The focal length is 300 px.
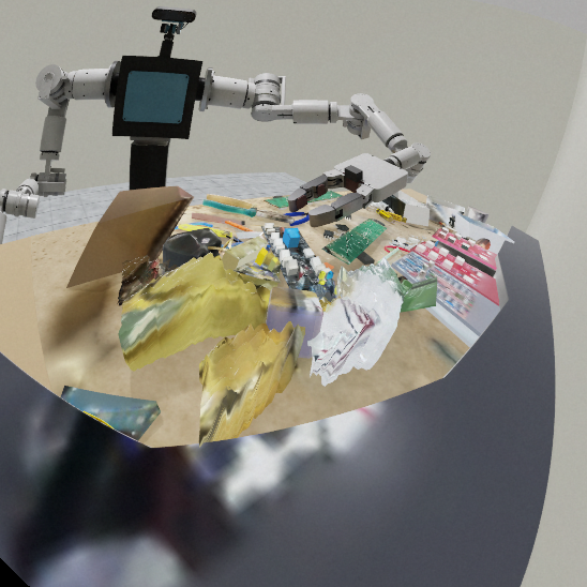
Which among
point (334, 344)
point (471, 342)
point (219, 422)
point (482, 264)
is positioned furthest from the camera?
point (482, 264)

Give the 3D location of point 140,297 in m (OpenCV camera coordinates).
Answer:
(-0.151, 0.006, 0.268)

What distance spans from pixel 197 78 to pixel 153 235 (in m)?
0.740

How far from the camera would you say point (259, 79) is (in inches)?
35.52

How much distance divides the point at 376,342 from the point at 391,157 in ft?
1.972

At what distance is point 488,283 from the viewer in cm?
51.2

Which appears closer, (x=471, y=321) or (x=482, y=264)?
(x=471, y=321)

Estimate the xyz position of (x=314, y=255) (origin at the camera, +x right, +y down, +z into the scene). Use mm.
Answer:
(36, -65, 505)

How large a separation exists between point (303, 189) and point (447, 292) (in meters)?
0.396

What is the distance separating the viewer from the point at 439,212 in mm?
893

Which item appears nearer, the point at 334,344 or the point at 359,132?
the point at 334,344

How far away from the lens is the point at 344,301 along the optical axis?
300 millimetres

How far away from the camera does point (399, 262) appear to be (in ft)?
1.606

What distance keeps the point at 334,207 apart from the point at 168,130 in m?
0.686

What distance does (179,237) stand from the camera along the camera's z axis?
388 millimetres

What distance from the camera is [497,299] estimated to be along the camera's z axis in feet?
1.511

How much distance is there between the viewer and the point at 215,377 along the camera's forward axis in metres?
0.199
